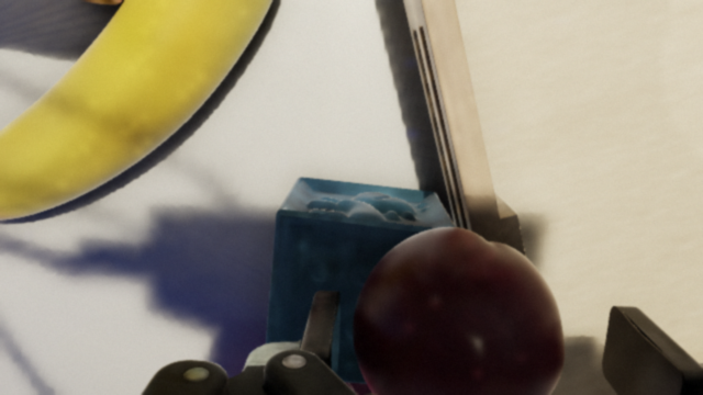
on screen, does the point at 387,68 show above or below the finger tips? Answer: Above
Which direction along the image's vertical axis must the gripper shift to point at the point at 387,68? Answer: Up
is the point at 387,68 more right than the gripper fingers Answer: No
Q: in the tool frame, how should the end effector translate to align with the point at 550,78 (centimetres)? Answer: Right: 3.5 centimetres and up: 6.8 centimetres
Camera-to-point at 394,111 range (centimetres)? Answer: 20.6 centimetres
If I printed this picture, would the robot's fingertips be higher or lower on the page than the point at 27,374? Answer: Higher
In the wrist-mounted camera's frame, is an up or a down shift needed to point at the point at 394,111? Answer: Up
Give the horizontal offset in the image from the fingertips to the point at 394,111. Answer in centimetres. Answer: Left: 2.0 centimetres
